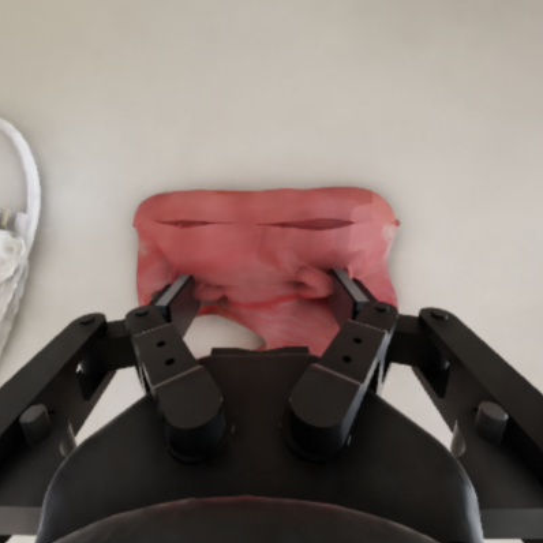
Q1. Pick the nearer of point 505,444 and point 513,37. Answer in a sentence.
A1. Point 505,444 is the nearer one.

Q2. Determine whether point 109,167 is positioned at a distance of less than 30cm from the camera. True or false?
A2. true

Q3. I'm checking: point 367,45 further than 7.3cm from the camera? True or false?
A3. true

